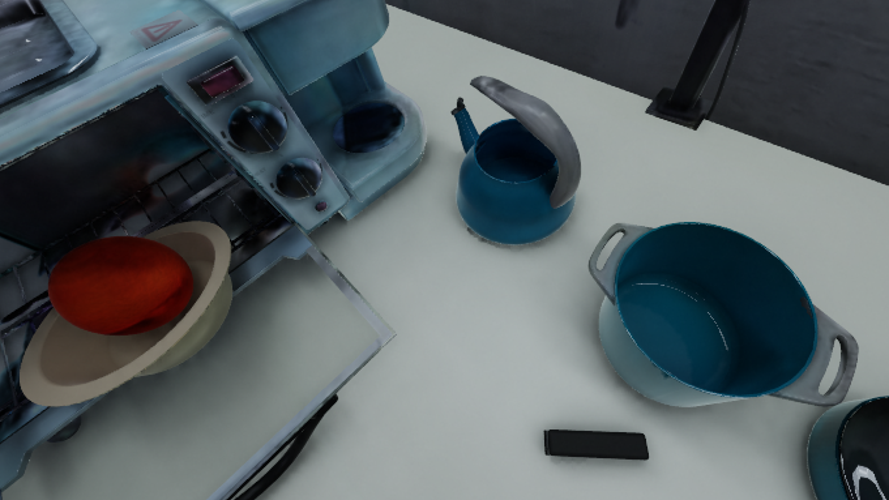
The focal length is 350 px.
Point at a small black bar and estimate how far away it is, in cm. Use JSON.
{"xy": [588, 440], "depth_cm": 23.5}
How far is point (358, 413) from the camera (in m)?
0.276
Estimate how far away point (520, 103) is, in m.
0.256
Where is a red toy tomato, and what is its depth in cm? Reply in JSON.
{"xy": [116, 291], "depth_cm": 22.4}
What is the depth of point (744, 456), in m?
0.240
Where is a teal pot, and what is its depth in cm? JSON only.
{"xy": [727, 317], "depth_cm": 28.0}
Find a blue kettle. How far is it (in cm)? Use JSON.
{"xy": [504, 200], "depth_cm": 30.1}
